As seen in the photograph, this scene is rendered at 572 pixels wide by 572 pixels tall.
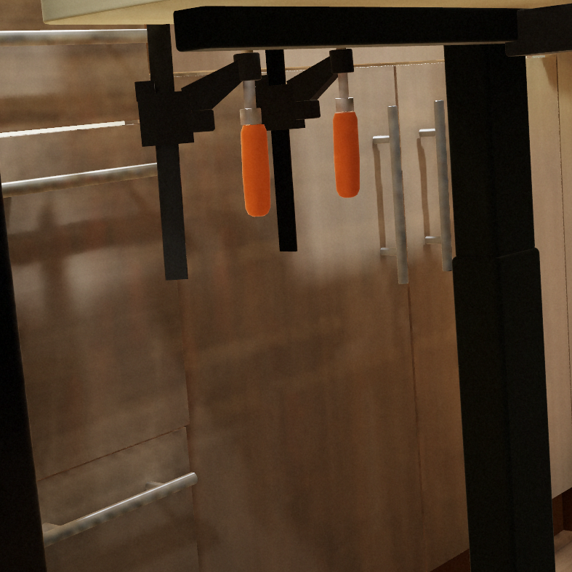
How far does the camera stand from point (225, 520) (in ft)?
4.218

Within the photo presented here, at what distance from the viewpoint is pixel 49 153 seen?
1078mm

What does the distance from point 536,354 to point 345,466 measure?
0.926 ft

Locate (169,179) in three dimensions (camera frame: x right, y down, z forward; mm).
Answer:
(-94, -87, 1031)

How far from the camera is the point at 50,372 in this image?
1.086m

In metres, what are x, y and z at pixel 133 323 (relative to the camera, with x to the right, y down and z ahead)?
(-0.140, 0.034, 1.163)

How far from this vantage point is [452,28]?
43.57 inches

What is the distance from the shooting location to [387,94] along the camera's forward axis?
148.0cm

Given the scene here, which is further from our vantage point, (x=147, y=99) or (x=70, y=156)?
(x=70, y=156)

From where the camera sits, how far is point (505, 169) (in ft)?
4.033

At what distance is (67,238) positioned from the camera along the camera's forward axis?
3.597 feet

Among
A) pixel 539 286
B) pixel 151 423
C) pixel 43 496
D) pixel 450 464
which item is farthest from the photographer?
pixel 450 464

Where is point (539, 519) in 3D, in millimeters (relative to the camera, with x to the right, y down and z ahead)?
(257, 236, 1288)

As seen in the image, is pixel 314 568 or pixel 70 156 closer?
pixel 70 156

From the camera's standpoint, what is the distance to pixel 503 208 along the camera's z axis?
1.228m

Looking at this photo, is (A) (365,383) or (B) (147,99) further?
(A) (365,383)

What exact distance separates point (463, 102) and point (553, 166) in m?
0.615

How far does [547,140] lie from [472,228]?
1.963 feet

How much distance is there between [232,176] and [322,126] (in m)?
0.158

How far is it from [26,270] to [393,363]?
574mm

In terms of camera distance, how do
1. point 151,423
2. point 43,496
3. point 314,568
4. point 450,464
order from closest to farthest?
point 43,496 → point 151,423 → point 314,568 → point 450,464

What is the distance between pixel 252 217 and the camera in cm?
130.4

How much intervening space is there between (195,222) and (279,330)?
0.172 m
